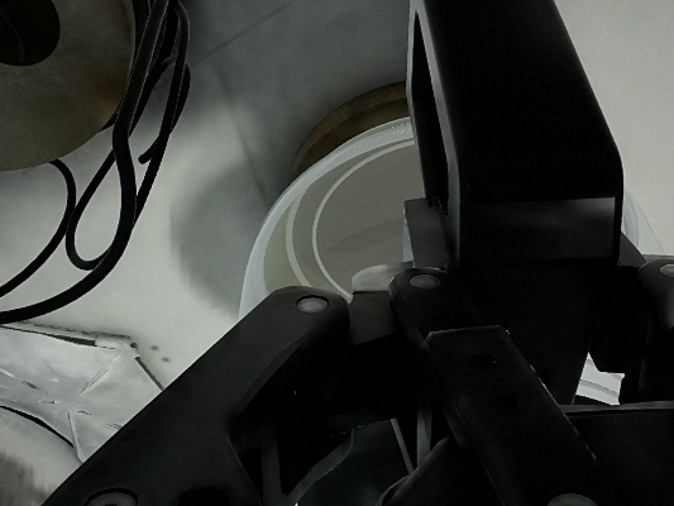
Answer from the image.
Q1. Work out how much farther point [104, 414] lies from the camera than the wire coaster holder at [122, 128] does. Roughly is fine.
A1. 0.19 meters.

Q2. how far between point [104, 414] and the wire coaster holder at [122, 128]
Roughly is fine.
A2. 0.22 meters.

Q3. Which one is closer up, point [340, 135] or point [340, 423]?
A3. Point [340, 423].

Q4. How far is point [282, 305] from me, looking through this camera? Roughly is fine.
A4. 0.12 meters.

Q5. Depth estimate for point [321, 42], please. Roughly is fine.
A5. 0.25 meters.

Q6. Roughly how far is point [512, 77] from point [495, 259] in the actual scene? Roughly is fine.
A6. 0.04 meters.

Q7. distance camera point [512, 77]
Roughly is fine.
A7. 0.15 meters.

